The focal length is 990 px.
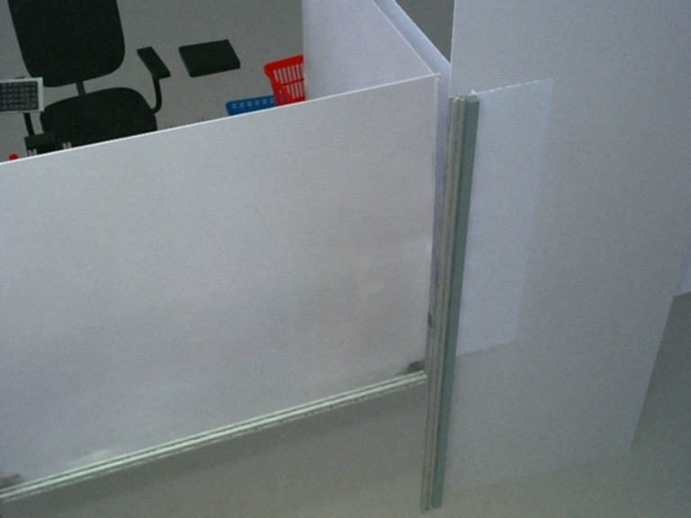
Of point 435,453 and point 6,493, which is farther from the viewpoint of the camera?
point 435,453

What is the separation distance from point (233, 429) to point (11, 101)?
4.529 feet

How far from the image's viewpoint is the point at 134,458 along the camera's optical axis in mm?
2725

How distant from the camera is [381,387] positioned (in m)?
2.92

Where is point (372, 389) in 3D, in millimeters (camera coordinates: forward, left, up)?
(2907, -81, -384)

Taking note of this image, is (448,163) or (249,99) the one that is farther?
(249,99)

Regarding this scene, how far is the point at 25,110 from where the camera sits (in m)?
3.31

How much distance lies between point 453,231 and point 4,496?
4.547ft

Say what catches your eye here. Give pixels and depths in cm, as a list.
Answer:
- computer keyboard (19, 93): 331.3 cm
- red plastic basket (267, 66): 382.9 cm

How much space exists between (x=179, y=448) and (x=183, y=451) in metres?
0.02

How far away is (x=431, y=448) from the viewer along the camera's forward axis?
3.20 metres

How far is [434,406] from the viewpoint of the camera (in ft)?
10.06

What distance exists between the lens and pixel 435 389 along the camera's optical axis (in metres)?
3.00

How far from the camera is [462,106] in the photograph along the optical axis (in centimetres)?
234.8

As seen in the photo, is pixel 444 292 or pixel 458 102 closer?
pixel 458 102

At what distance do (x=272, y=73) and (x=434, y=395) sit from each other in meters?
1.52

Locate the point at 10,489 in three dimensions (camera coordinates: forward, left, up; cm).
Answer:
(265.1, 89.8, -61.8)

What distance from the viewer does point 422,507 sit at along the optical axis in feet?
11.15
